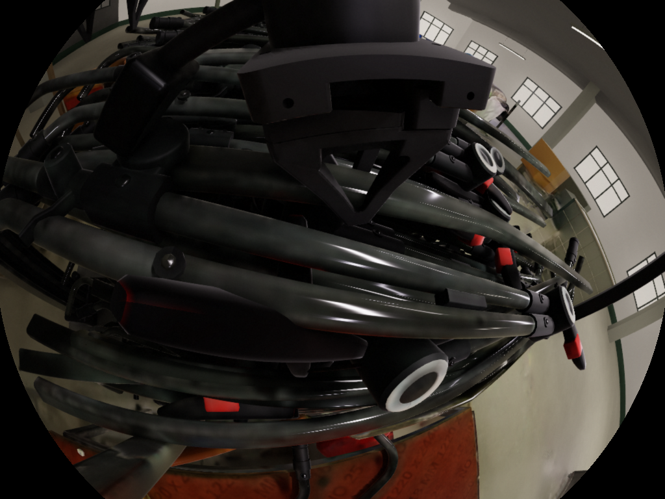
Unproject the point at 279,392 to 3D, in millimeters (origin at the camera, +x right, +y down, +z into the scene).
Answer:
(-43, 116, 161)

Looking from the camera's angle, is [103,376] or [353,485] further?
[353,485]

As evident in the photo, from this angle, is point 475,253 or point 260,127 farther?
point 475,253

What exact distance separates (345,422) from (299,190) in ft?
0.605

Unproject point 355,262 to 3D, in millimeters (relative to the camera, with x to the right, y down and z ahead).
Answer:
(10, 6, 103)

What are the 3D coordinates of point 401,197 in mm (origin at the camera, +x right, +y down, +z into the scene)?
(41, -31, 132)

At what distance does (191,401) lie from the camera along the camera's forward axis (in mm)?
149

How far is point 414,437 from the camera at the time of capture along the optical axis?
13.72 inches

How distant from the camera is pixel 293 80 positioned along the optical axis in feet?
0.125

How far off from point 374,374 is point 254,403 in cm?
11.6

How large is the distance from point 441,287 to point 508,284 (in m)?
0.220

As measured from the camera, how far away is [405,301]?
4.14 inches

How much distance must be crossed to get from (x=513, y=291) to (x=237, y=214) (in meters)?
0.203

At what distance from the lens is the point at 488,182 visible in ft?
0.905

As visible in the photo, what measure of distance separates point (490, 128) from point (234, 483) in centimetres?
73.8

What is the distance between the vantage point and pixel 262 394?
0.155 metres

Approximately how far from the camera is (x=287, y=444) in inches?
5.64

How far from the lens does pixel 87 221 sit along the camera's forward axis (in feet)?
0.368

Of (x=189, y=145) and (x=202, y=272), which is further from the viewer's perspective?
(x=189, y=145)

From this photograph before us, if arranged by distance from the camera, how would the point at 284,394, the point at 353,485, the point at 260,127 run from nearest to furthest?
1. the point at 284,394
2. the point at 260,127
3. the point at 353,485

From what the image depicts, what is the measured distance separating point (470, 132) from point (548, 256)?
23.1cm

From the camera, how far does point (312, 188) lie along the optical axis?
0.096 metres

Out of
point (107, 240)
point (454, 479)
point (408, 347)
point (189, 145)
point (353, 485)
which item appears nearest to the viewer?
point (107, 240)
